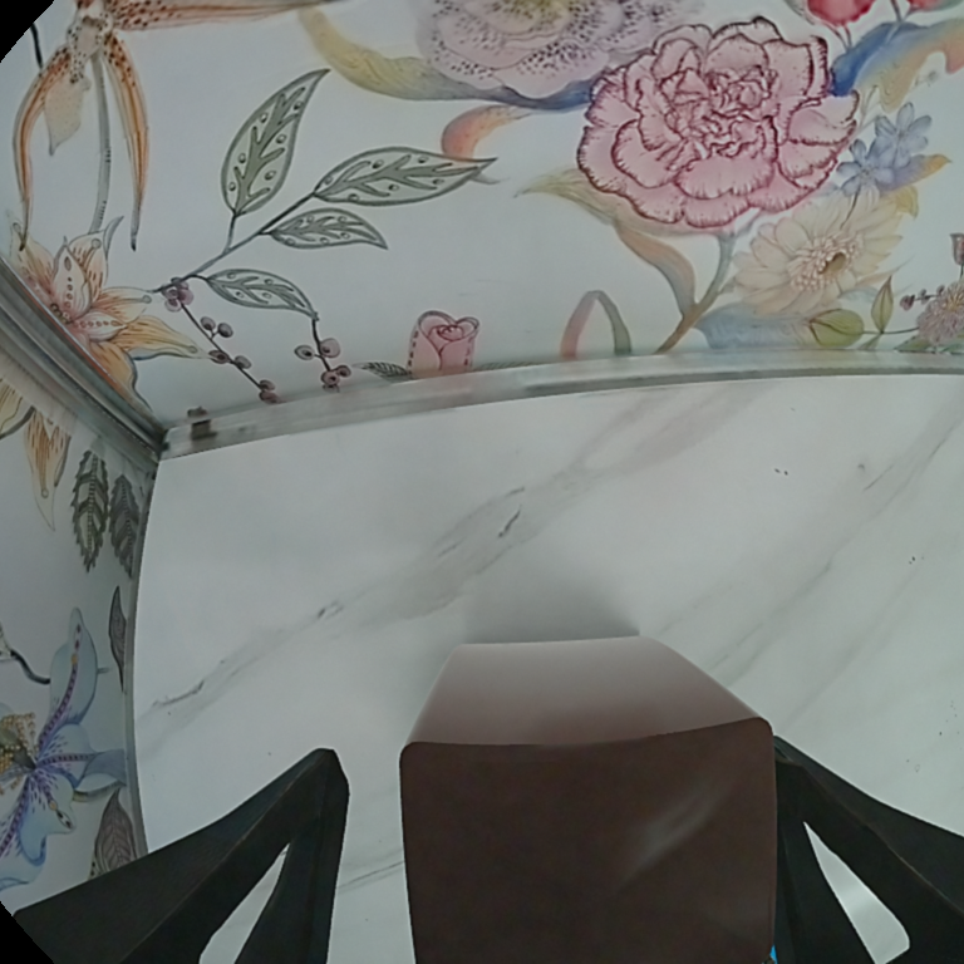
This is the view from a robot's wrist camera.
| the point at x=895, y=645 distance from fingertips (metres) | 0.254 |
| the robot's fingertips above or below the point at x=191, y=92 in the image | below |
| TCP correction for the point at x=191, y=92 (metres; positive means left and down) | [0.155, -0.217] |
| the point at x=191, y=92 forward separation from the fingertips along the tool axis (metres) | 0.102 |
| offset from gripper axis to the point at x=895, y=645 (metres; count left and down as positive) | [-0.215, 0.074] |
